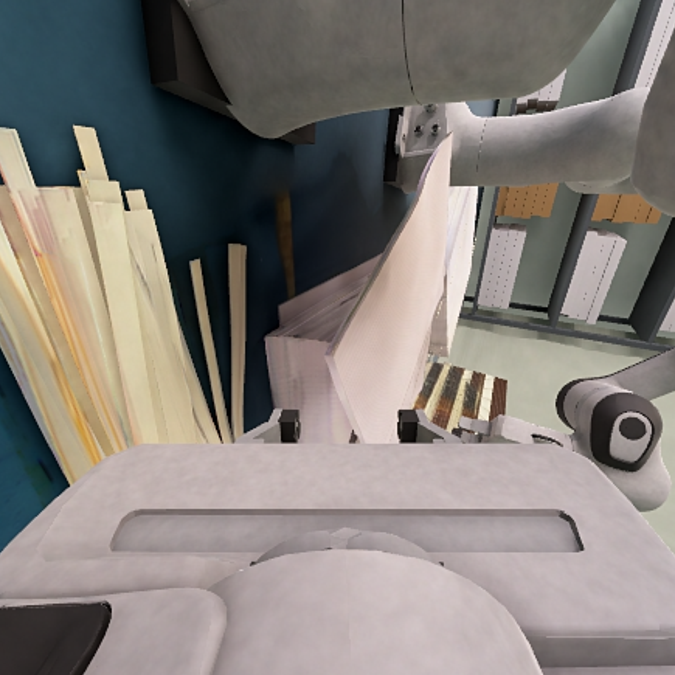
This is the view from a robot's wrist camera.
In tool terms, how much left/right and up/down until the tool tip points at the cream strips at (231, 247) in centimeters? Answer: 10.6 cm left and 9.6 cm up
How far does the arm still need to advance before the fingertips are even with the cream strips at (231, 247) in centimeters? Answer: about 13.3 cm
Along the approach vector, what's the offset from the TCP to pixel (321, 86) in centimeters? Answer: about 9.9 cm
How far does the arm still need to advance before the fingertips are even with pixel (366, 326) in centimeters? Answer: about 10.9 cm
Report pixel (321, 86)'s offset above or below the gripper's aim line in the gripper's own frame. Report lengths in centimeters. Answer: 20.4 cm up
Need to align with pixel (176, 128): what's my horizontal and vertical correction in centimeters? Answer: 12.9 cm left and 18.1 cm up
